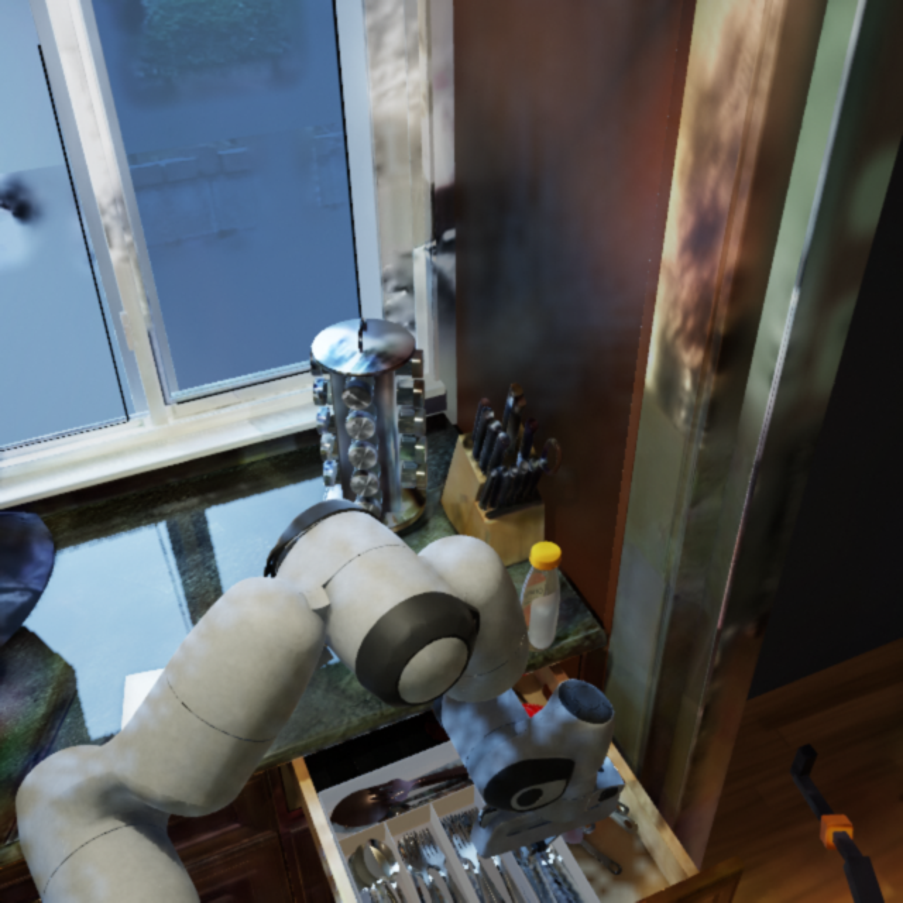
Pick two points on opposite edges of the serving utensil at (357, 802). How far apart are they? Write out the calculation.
True size ~ 5.3 cm
Endpoints: (354, 791), (365, 825)
Size in the image = sqrt((365 - 354)**2 + (825 - 791)**2) = 36 px
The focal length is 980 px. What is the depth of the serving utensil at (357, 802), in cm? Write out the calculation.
Distance = focal length * true size / size in the image = 980 * 5.3 / 36 = 144.3 cm
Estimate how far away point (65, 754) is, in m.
0.881
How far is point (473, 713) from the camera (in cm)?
114.7
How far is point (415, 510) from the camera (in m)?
1.693
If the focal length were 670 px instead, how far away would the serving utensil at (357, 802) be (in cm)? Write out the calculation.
Distance = focal length * true size / size in the image = 670 * 5.3 / 36 = 98.6 cm
